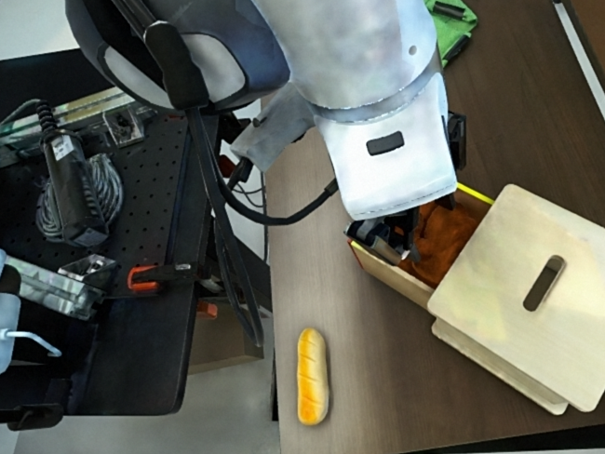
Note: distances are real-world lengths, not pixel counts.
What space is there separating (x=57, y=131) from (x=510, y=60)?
0.638 meters

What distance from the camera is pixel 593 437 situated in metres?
0.467

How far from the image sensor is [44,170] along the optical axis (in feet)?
2.355

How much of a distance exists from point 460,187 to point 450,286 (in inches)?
4.32

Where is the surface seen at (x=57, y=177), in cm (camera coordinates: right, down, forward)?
(-31.5, -6.4, 63.1)

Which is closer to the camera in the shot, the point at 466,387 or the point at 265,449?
the point at 466,387

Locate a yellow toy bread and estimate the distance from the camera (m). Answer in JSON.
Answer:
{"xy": [314, 352], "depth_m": 0.480}

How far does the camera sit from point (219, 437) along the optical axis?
3.988 feet

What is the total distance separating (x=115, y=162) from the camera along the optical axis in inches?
26.97

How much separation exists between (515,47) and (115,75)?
556mm

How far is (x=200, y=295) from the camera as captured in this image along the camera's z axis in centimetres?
62.2

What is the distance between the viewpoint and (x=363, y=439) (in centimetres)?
45.0

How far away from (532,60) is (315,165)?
1.095ft

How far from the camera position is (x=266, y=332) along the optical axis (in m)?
1.294

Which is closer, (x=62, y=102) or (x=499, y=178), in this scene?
(x=499, y=178)

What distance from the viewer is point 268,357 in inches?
49.66

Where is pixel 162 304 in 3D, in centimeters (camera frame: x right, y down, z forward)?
(-17.0, 9.8, 57.9)

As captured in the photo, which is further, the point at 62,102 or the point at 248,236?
the point at 248,236
